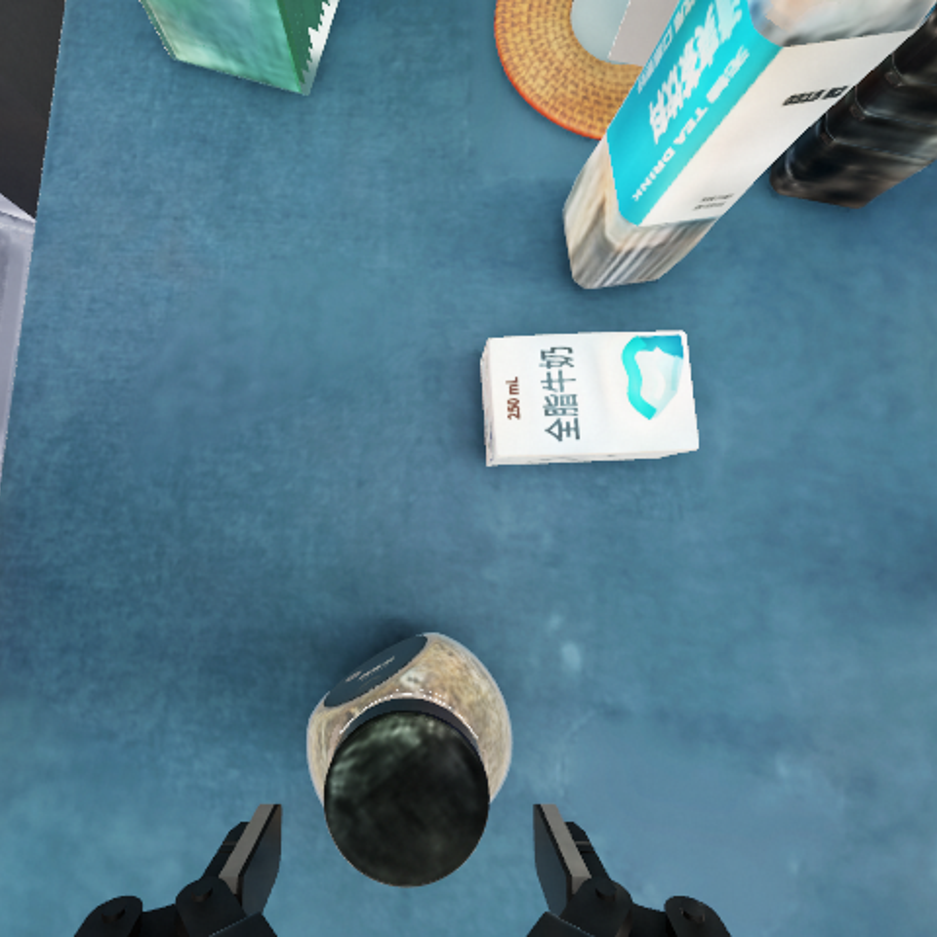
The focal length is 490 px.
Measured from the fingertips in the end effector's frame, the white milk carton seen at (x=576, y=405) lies 9 centimetres right, 16 centimetres up and 6 centimetres forward.
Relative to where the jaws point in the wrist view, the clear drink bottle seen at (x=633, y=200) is 25 centimetres up.
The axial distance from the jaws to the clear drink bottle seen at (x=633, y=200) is 2 centimetres.
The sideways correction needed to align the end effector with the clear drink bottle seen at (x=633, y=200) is 10 centimetres right.
